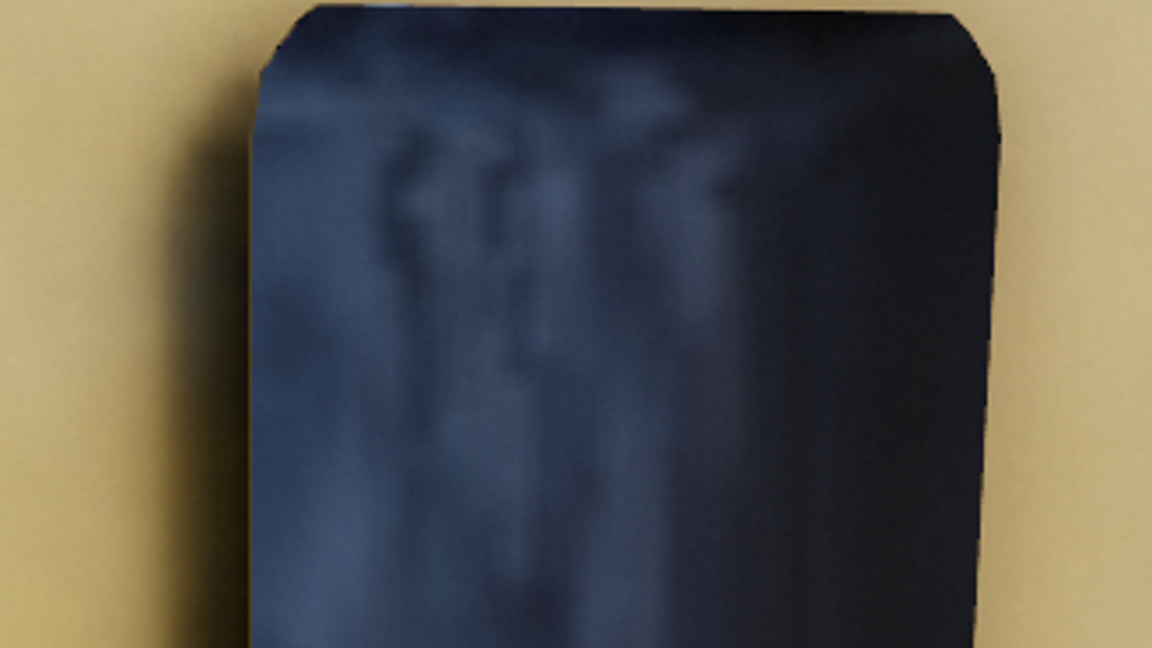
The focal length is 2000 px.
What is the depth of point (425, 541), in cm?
9.7
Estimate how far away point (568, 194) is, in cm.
9.8
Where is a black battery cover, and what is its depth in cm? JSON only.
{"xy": [667, 366], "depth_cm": 10.0}
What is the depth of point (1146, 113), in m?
0.106
